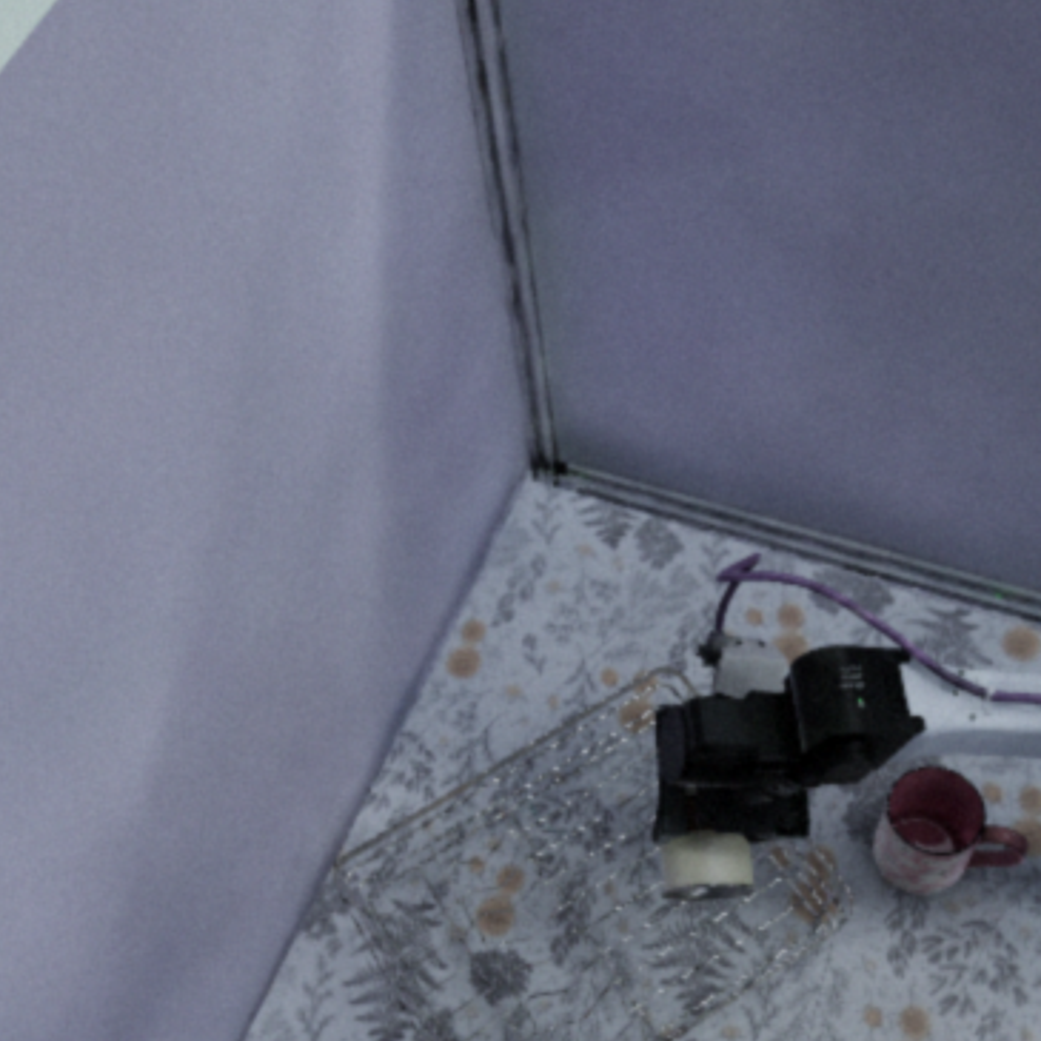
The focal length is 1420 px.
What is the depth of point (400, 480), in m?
1.372
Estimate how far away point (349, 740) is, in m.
1.447
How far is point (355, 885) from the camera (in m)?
1.471
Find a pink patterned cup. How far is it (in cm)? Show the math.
Position in the image: (936, 802)
Edge pixels: (922, 767), (959, 875)
Size in pixels = √((959 - 922)² + (875 - 767)²) = 114 px
Actual size ≈ 10.6 cm
Distance from the camera = focal length × actual size / size in pixels = 1420 × 10.6 / 114 = 132.0 cm
